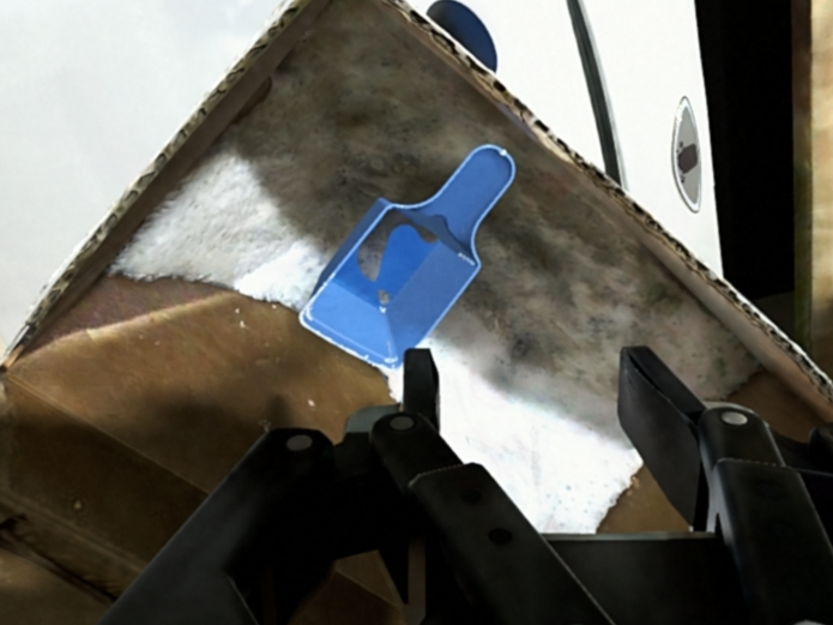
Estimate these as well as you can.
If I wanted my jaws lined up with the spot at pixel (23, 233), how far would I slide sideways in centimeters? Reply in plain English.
The lateral move that lines the hand up with the spot at pixel (23, 233) is 27.9 cm to the left.
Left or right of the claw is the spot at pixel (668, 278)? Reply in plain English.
The side of the gripper that the spot at pixel (668, 278) is on is the right.
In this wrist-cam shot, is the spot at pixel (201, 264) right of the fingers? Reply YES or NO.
NO
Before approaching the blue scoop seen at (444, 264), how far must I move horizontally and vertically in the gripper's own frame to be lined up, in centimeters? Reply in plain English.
The in-plane displacement from the gripper axis to the blue scoop seen at (444, 264) amounts to 0.9 cm to the left and 1.8 cm down.
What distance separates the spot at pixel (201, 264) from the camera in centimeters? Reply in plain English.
The z-distance from the camera to the spot at pixel (201, 264) is 30.5 cm.
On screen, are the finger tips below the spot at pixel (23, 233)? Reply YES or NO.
YES.
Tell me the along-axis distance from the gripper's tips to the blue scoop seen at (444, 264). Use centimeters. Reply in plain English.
Ignoring sideways offset, the blue scoop seen at (444, 264) is ahead of the fingertips along the gripper's pointing direction by 17.8 cm.
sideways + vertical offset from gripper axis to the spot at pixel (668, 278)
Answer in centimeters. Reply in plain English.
Aligning the claw with the spot at pixel (668, 278) in the tool frame takes 10.7 cm to the right and 2.2 cm down.
